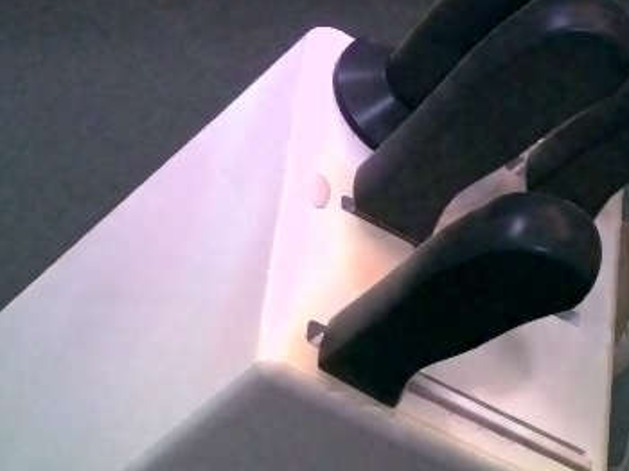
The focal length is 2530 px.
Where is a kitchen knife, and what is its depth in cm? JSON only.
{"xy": [595, 33], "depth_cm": 36.8}
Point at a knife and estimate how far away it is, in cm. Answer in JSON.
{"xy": [412, 315], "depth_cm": 35.9}
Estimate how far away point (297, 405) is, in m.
0.380
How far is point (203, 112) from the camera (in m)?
0.583
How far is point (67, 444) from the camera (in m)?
0.430
